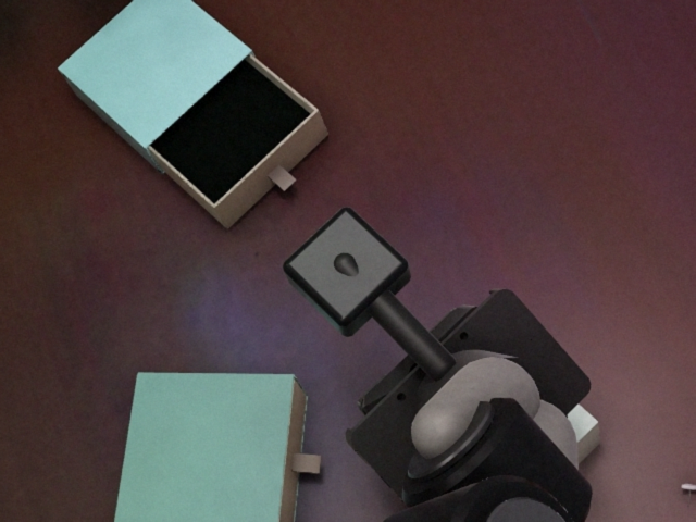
In the actual world, the light blue jewelry box at column 150, row 46 is how far from the point at column 246, row 108 (m)? No need to be exact. Tell me briefly. Answer: 0.08 metres
Give me the range from the camera to the point at column 479, row 290. Give it in m. No need to be exact. Answer in a sentence. Answer: The point at column 479, row 290 sits about 0.82 metres away.
What is the depth value of the light blue jewelry box at column 150, row 46 (m)? No need to be exact. Tell me briefly. Answer: Maybe 0.90 metres.
Estimate how far from the lens the point at column 92, row 72 is. Give it in m. No need to be exact. Answer in a sentence. Answer: The depth is 0.90 metres.
Give me the depth of the point at column 222, row 139. Give it in m. No need to be exact. Tell me briefly. Answer: Around 0.87 metres.
How much is the distance from the point at column 222, row 139 to the point at column 338, row 417 (m)? No need to be exact. Tell me briefly. Answer: Around 0.19 metres, point to point.
